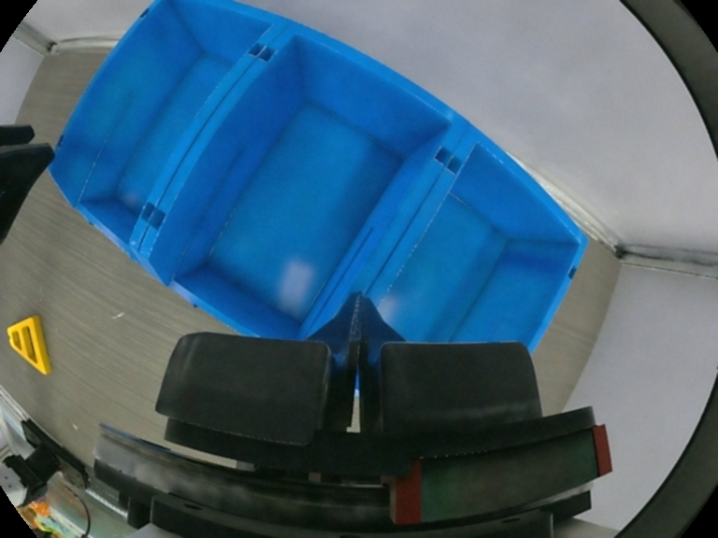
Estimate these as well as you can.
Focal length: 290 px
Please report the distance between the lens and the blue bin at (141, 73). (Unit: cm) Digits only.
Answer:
17.9
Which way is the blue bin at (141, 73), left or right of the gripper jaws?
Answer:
left
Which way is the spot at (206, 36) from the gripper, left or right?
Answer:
left
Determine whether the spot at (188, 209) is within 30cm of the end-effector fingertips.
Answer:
Yes.
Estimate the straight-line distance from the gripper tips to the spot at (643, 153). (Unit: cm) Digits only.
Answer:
30.2
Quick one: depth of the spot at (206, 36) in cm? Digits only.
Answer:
20.0
